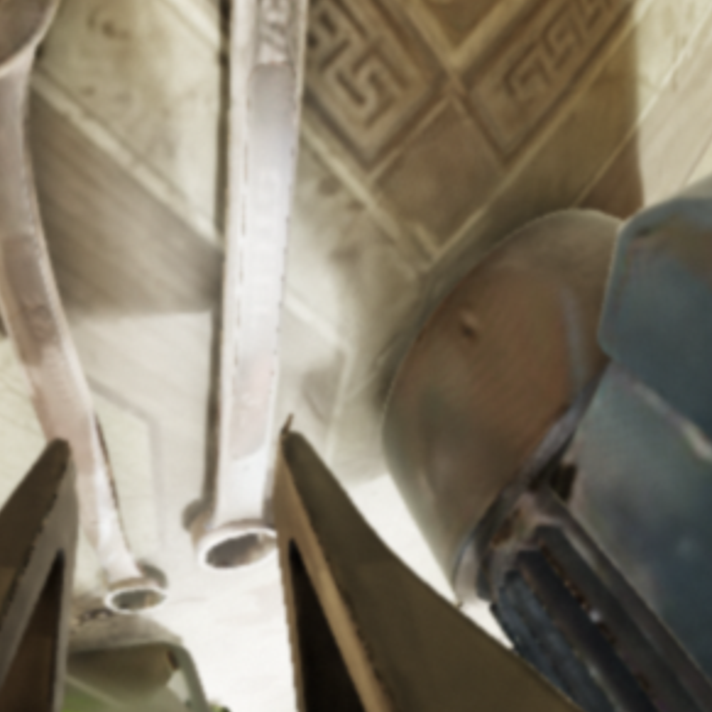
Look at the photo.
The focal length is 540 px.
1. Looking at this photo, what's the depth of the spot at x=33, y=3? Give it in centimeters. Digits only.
6.0
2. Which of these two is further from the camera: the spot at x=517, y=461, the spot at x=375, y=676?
spot at x=517, y=461
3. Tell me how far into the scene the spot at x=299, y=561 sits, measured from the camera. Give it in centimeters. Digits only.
9.3
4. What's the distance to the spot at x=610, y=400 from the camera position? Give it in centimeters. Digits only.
9.6
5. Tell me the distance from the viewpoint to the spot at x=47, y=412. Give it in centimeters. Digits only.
11.0
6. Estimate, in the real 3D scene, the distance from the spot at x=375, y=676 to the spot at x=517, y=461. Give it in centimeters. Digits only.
6.8
